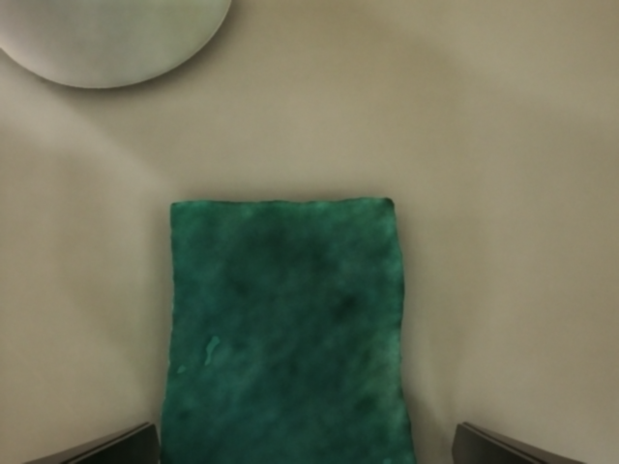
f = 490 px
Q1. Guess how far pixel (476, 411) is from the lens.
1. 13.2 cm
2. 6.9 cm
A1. 1. 13.2 cm

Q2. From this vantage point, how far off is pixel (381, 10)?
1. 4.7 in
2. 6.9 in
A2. 2. 6.9 in

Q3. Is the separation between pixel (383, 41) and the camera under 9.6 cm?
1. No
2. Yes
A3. 1. No

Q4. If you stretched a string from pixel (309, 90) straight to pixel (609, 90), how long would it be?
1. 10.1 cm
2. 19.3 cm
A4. 1. 10.1 cm

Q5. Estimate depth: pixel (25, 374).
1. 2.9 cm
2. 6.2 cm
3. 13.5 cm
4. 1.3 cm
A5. 3. 13.5 cm

